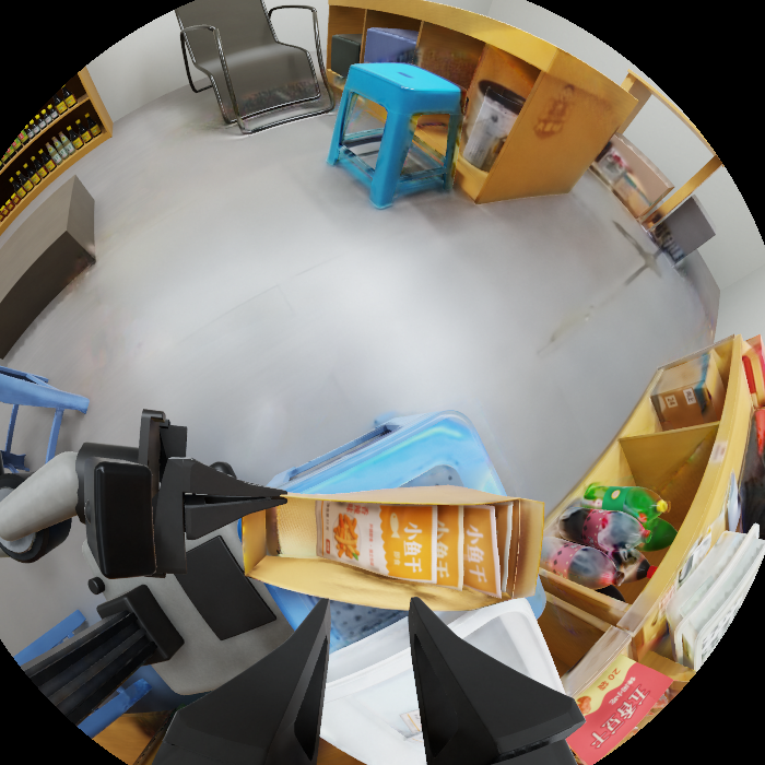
Input: How far must the jaws travel forward to reach the level of the orange snack packet located at (480, 550)? Reply in plain English.
Output: Along the tool axis, the orange snack packet located at (480, 550) sits beyond the tool tip by 0.067 metres.
Input: To get my fingers lined up with the light blue plastic stool located at (401, 465), which way and how far do I move sideways? Reply in plain English.
Output: Taken left-right from the claw, the light blue plastic stool located at (401, 465) is located 0.036 metres right.
Input: What movement along the gripper's own three axes takes its tips to the surface at (373, 710)? Reply in plain English.
Output: The hand-frame displacement from the fingertips to the surface at (373, 710) is 0.011 metres right, 0.292 metres down and 0.076 metres forward.
Input: To grab the orange snack packet located at (480, 550), do I steer left or right? Reply in plain English.
Output: In this image, the orange snack packet located at (480, 550) sits on the gripper's right.
Input: Is the tool tip left of the surface at (294, 581)?
Output: no
Input: How far does the camera sit from the light blue plastic stool located at (401, 465)? Reply in plain English.
Output: The light blue plastic stool located at (401, 465) has a depth from the camera of 0.279 metres.
Input: How much further along its pointing direction must the tool tip go to reach the level of the surface at (462, 518)? Reply in plain English.
Output: Only counting the approach direction, the surface at (462, 518) is forward of the fingertip plane by 0.084 metres.
Input: Do we move right or left to line up with the surface at (462, 518)? Reply in plain English.
Output: The lateral correction needed for the surface at (462, 518) is to the right.
